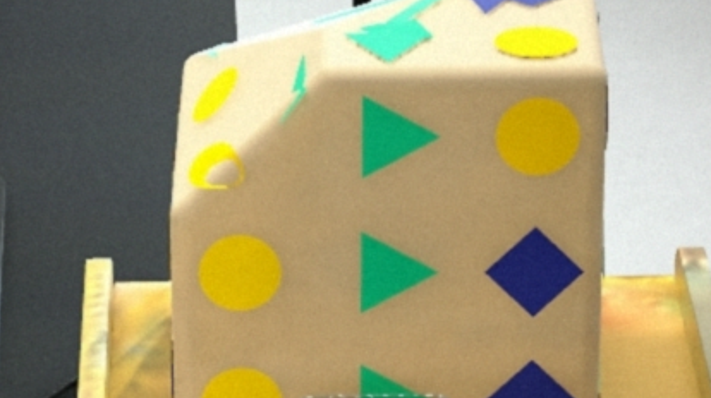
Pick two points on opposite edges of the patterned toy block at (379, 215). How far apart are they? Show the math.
Physical span: about 17.8 cm
Edges: (168, 215), (602, 215)
Span in pixels = 602 - 168 = 434 px
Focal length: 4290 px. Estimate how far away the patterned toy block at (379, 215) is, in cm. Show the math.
Distance from the camera = focal length * physical span / span in pixels = 4290 * 17.8 / 434 = 175.9 cm
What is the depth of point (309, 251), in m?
1.779
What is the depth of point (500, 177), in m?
1.759
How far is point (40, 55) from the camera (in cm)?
308.0
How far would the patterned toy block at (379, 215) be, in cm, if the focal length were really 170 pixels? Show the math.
Distance from the camera = focal length * physical span / span in pixels = 170 * 17.8 / 434 = 7.0 cm
